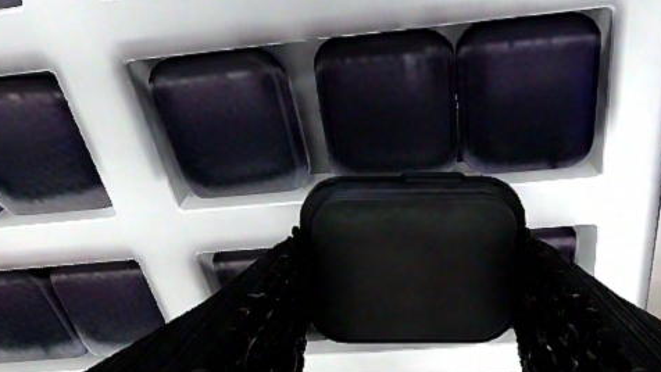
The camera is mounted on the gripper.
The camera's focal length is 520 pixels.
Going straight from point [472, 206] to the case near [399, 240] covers 1.6 centimeters.
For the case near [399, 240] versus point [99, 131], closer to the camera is the case near [399, 240].
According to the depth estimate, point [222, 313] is 7.3 centimeters from the camera.
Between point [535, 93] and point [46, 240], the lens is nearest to point [535, 93].
